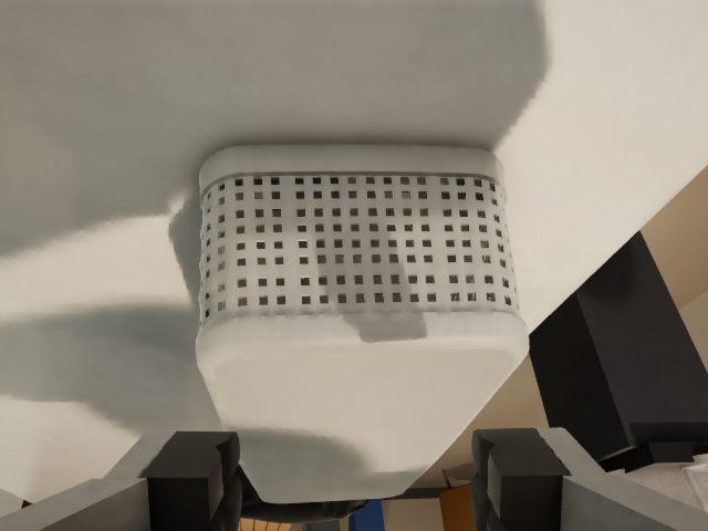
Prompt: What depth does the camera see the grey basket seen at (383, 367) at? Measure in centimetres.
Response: about 13.1 centimeters

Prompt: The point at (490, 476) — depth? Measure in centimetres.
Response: about 7.2 centimeters

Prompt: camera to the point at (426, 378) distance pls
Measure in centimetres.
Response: about 13.9 centimeters

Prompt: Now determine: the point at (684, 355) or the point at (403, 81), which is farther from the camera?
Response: the point at (684, 355)

